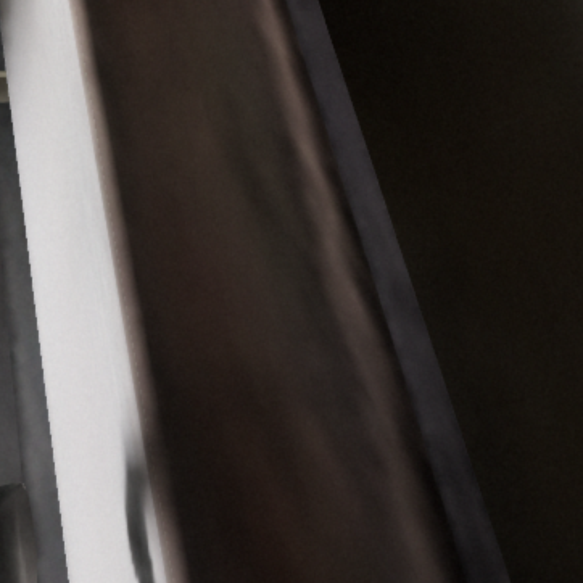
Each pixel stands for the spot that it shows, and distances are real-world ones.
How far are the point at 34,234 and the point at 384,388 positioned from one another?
0.325 feet

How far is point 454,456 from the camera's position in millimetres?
115

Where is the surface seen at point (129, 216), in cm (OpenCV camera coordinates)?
(-2.1, -1.0, 11.2)

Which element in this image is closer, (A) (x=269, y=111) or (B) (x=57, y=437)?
(A) (x=269, y=111)

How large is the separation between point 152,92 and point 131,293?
32 mm

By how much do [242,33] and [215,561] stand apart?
79mm

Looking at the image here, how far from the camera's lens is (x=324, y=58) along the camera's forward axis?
140 millimetres

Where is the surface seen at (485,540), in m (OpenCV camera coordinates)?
(0.025, 0.032, 0.112)

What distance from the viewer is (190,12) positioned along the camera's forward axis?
13.1 centimetres

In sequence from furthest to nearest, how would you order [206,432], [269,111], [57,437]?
[57,437] > [269,111] > [206,432]

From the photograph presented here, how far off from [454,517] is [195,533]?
3.4cm

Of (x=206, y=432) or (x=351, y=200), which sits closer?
(x=206, y=432)

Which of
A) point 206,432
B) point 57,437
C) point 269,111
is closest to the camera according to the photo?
point 206,432

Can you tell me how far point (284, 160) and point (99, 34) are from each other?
1.28 inches

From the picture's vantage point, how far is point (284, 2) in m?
0.14

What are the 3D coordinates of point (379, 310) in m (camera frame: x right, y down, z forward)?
(0.012, 0.003, 0.119)

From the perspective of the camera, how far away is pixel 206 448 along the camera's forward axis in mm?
103

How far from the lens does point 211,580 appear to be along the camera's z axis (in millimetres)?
97

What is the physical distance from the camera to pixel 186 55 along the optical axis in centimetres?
12.7

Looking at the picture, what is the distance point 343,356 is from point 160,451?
2.7 centimetres

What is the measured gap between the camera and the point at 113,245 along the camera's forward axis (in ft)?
0.36

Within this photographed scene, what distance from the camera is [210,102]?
0.12m

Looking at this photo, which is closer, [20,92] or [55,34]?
[55,34]
